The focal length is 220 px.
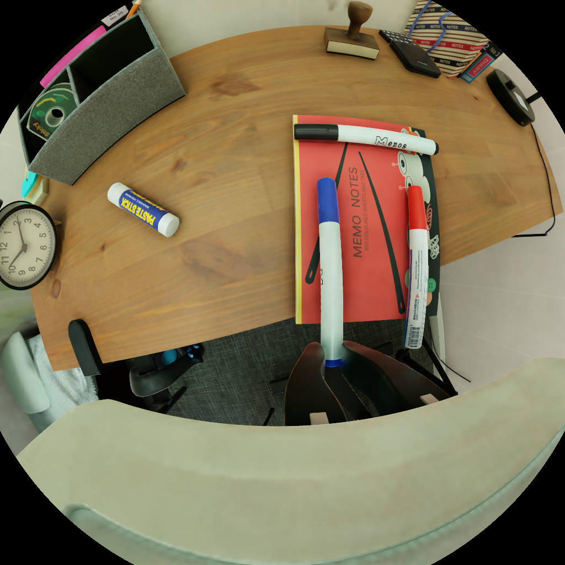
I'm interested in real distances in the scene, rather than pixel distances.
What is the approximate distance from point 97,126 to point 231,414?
118.7 cm

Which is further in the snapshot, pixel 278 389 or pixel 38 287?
pixel 278 389

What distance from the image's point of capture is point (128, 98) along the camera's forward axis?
4.67 inches

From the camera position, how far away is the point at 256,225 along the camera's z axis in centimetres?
16.9

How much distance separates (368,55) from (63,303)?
1.573 ft

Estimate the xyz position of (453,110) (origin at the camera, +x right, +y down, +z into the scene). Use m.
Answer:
(0.219, -0.222, 0.157)

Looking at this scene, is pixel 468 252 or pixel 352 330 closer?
pixel 468 252

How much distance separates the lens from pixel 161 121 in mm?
162

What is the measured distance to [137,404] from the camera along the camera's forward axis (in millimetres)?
843

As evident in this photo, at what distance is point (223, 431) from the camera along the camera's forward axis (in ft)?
0.14

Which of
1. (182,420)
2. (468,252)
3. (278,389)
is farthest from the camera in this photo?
(278,389)

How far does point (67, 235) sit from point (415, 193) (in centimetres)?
36.3

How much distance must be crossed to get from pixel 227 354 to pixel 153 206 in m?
0.90

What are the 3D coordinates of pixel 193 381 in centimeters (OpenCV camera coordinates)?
(-44.0, 49.2, 95.7)

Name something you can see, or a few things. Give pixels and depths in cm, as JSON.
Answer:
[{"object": "wooden stamp", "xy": [369, 48], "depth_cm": 13.5}, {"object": "blue ended marker", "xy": [333, 334], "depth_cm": 13.4}]

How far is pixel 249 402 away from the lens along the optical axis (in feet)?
3.16

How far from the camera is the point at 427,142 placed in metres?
0.13

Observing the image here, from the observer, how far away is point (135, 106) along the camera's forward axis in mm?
134
